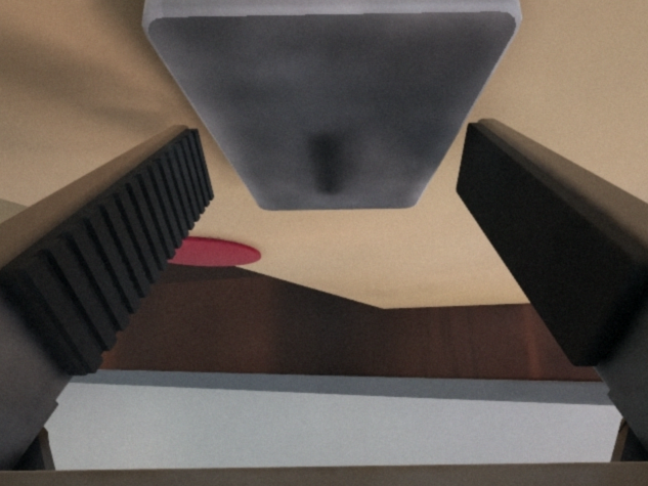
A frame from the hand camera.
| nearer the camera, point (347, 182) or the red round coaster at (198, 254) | Point (347, 182) |
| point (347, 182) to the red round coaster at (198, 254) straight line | 0.190m |
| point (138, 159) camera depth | 0.073m |
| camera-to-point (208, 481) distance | 0.022m |
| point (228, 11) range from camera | 0.052m |
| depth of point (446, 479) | 0.021m |
